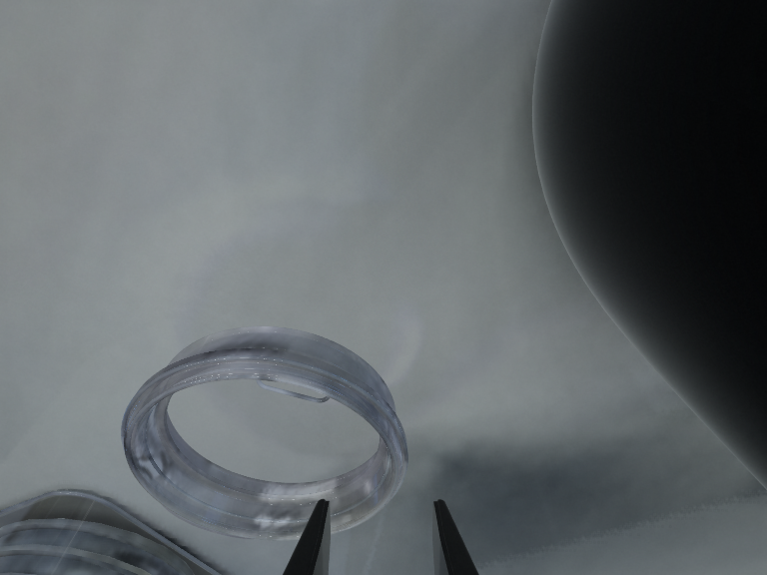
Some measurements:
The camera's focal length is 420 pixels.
the clear plastic ring at x=192, y=445 left/right of gripper	left
planar TCP move to the spot at x=489, y=273	1.1 inches to the right and 2.5 inches up
fingertips to the clear plastic ring at x=192, y=445 along approach axis	0.7 inches
left or right from the gripper to the spot at x=108, y=244	left
the spot at x=411, y=495 separation from fingertips	2.2 inches
end effector approach distance the spot at x=489, y=273	0.4 inches
